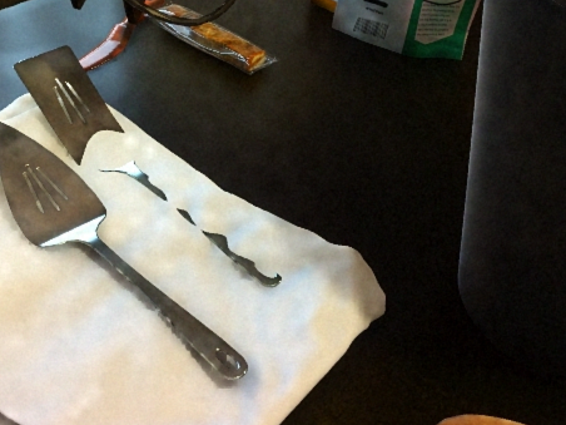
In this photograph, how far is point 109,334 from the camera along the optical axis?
53.1cm

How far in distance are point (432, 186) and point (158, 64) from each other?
29.3 cm

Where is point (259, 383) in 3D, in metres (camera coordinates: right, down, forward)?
(-0.014, 0.104, 0.520)

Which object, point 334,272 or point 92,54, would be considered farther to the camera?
point 92,54

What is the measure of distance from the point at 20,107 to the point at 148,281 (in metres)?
0.24

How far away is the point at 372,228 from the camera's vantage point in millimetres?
669

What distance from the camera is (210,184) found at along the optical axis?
64.6cm

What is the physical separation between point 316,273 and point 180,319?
9.7cm

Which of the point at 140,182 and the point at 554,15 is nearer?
the point at 554,15

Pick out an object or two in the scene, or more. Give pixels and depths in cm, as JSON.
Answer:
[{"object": "orange plastic knife", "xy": [107, 53], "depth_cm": 82.0}, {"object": "metal slotted spatula", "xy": [77, 217], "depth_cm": 60.7}]

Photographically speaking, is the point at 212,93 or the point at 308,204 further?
the point at 212,93

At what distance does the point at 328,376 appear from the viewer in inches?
21.73

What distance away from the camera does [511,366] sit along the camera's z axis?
22.67 inches

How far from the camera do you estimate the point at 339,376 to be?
0.55 metres

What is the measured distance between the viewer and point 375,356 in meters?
0.57

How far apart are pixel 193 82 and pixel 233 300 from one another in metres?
0.29

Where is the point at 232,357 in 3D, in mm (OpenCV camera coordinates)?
(-31, 90, 526)

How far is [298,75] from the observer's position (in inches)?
32.79
